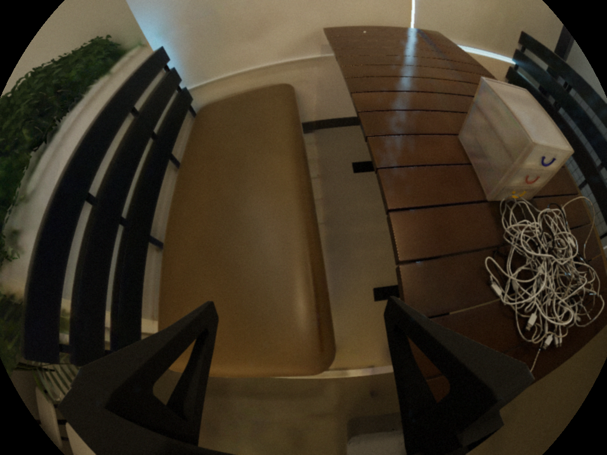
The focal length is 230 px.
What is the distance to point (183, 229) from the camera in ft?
2.605

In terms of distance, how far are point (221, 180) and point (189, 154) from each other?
0.309 meters

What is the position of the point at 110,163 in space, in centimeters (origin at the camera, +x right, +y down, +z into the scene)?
(-65.8, -21.7, 55.8)

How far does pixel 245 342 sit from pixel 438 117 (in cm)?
77.4

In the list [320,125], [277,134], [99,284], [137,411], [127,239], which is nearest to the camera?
[137,411]

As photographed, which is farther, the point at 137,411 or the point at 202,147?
the point at 202,147

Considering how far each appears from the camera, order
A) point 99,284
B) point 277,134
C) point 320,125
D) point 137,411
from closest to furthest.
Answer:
point 137,411, point 99,284, point 277,134, point 320,125

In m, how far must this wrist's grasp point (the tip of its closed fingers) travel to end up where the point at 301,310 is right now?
0.536

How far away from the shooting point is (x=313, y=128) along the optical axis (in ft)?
4.888

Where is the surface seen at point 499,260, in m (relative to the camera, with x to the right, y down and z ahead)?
(0.314, 0.053, 0.267)

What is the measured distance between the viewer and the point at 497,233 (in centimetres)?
28.5

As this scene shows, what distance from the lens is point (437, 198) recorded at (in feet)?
1.086

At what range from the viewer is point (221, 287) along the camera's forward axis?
2.207 feet

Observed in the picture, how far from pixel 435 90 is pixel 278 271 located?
690 mm

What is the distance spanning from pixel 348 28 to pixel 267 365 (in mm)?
1326

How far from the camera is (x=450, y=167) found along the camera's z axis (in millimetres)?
352

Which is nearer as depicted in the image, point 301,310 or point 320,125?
point 301,310

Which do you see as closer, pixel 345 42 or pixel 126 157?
pixel 126 157

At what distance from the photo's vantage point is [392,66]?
53.3 centimetres

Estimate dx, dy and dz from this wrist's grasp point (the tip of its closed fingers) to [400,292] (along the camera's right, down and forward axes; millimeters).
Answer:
(138, 49, 183)

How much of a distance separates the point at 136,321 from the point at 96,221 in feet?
1.101

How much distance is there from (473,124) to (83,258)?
954mm

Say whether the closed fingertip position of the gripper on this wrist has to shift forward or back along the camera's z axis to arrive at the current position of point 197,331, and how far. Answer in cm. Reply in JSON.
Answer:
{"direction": "back", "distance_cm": 2.3}

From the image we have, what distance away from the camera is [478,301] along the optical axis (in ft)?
0.824

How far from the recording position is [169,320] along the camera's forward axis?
0.646m

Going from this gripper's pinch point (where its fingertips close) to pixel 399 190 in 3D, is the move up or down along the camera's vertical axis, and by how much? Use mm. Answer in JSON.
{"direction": "up", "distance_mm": 103}

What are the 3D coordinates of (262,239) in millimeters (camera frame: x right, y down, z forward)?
(-130, 39, 722)
